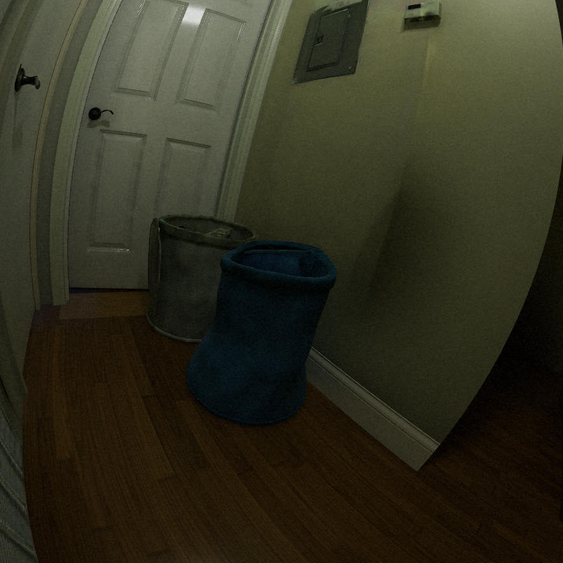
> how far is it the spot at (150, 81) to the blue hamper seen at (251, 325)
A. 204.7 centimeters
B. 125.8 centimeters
B
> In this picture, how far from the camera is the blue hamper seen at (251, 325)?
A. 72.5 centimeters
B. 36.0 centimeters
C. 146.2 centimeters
A
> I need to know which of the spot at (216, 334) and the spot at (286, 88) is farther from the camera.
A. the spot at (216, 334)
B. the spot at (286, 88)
B
